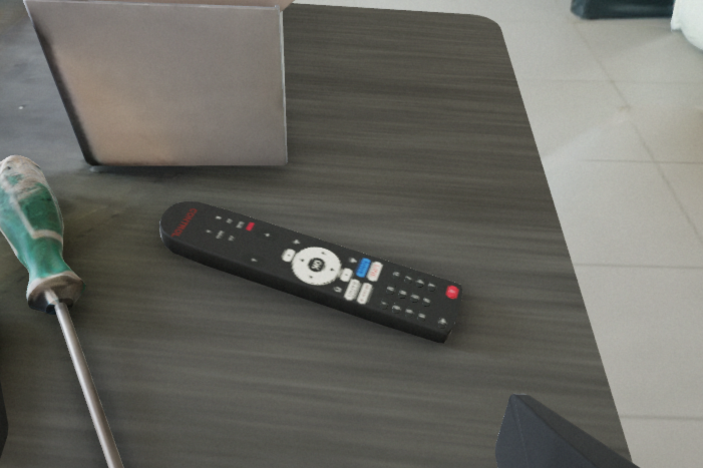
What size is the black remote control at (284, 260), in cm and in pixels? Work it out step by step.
Physical size ≈ 17.6 cm
Edges: (160, 221), (457, 315)
Size in the image = sqrt((457 - 160)^2 + (315 - 221)^2) = 312 px
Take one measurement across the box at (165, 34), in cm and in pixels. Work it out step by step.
Physical size ≈ 13.7 cm
Edges: (37, 36), (282, 34)
Size in the image = sqrt((282 - 37)^2 + (36 - 34)^2) = 245 px
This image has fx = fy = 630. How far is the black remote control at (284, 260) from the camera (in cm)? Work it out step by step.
Depth = focal length * physical size / size in the image = 630 * 17.6 / 312 = 35.5 cm
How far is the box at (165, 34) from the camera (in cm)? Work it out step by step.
Depth = focal length * physical size / size in the image = 630 * 13.7 / 245 = 35.2 cm
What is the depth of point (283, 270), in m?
0.351
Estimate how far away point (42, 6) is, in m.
0.339
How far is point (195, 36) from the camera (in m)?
0.354
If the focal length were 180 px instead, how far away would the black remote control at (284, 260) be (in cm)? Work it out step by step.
Depth = focal length * physical size / size in the image = 180 * 17.6 / 312 = 10.2 cm
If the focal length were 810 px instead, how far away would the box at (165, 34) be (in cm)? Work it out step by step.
Depth = focal length * physical size / size in the image = 810 * 13.7 / 245 = 45.3 cm
